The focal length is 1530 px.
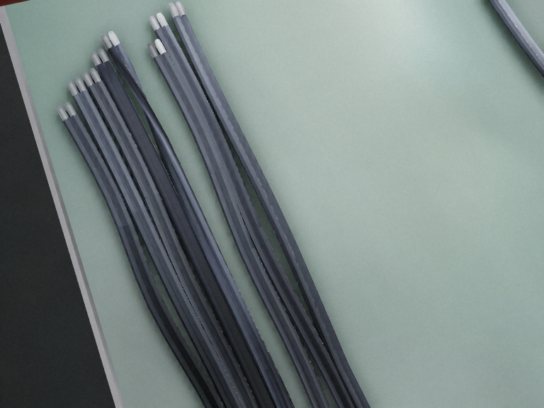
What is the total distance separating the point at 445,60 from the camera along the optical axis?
69.6 cm

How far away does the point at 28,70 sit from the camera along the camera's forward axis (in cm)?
66.5

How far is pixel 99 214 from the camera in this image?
651mm

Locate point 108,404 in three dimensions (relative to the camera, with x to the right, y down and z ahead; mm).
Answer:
(-147, 180, 1379)

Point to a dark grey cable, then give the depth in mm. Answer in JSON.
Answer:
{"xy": [263, 357], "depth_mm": 638}

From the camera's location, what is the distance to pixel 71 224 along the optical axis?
648 mm

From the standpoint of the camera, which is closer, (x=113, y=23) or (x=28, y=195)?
(x=113, y=23)

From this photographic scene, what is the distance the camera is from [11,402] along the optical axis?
136.6cm

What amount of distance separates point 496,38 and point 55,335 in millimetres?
774

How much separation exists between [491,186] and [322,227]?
79mm

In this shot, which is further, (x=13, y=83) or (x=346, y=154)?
(x=13, y=83)

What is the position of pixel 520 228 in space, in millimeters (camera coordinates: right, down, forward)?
(110, 11, 677)

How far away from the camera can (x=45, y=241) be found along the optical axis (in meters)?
1.41

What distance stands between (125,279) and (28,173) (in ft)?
2.64

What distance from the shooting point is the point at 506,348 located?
2.164 ft

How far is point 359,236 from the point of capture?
665 mm

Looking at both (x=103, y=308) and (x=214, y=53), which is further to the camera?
(x=214, y=53)

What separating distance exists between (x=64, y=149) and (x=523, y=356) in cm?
21.6
